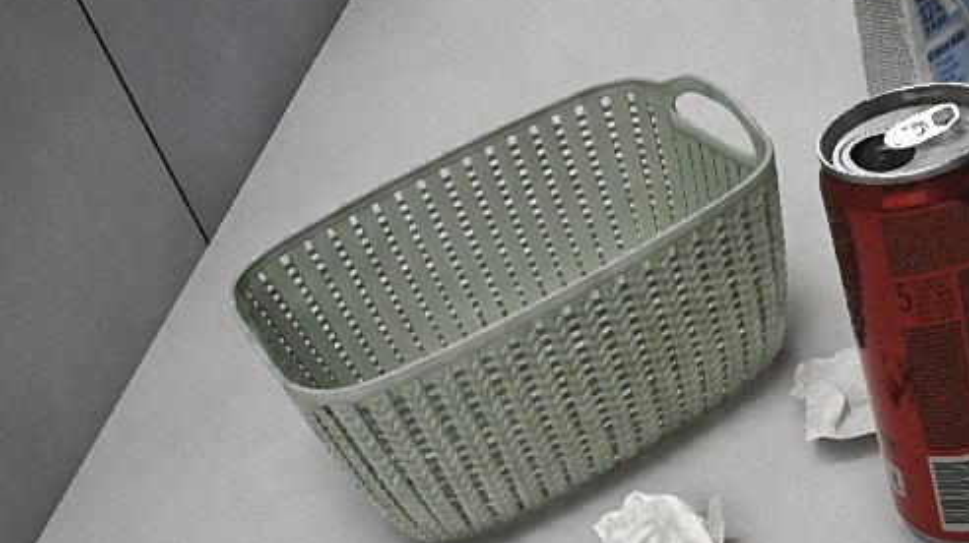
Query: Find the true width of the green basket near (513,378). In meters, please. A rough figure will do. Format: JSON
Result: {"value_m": 0.21}
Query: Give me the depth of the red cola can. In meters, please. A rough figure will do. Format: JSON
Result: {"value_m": 0.42}
